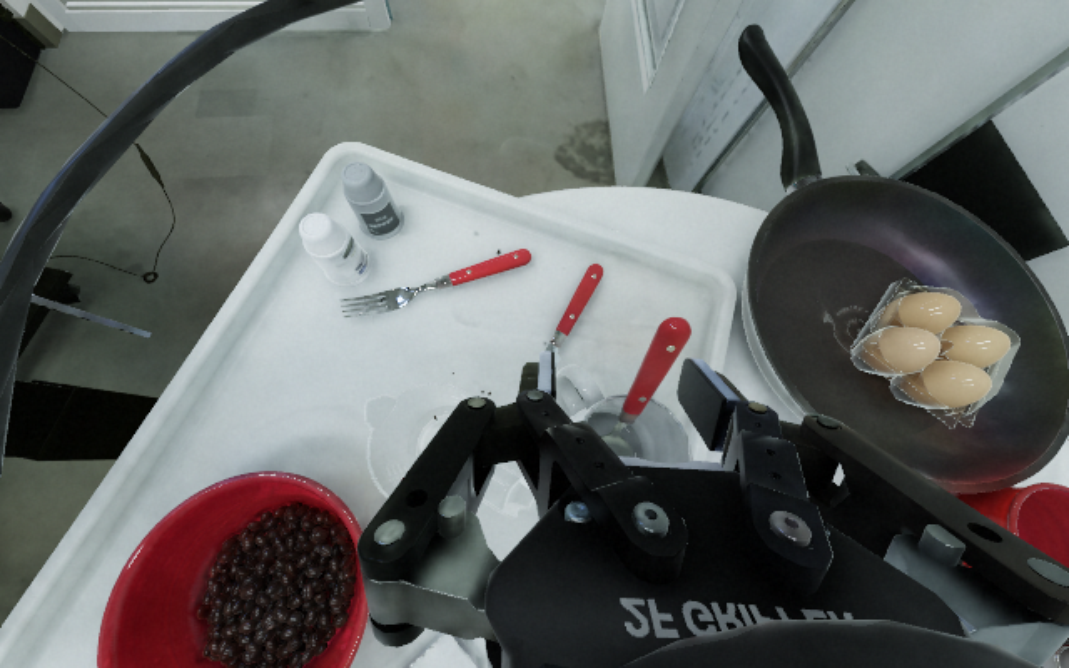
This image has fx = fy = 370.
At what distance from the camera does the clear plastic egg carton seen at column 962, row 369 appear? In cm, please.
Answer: 31.0 centimeters
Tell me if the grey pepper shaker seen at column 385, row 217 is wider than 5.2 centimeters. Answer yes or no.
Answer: no
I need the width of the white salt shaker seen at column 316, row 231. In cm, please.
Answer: 3.8 centimeters
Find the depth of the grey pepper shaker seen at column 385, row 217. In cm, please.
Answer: 36.0 centimeters
